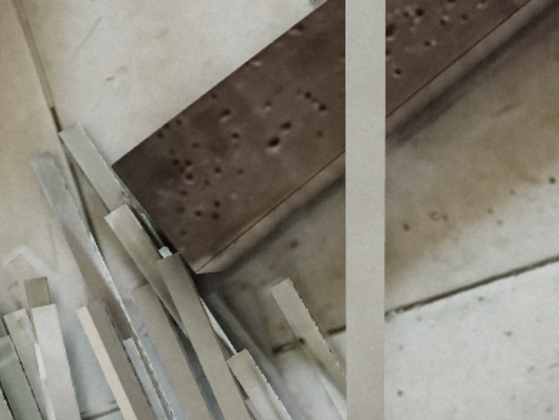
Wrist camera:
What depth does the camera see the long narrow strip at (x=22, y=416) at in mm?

193 mm

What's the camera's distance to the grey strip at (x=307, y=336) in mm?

166 mm

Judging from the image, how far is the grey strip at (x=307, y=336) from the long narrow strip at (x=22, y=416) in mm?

150 mm

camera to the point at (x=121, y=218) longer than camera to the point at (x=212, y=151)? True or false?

true

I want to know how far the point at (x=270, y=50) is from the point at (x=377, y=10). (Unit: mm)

72 mm

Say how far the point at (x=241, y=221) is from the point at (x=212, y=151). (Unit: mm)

34 mm

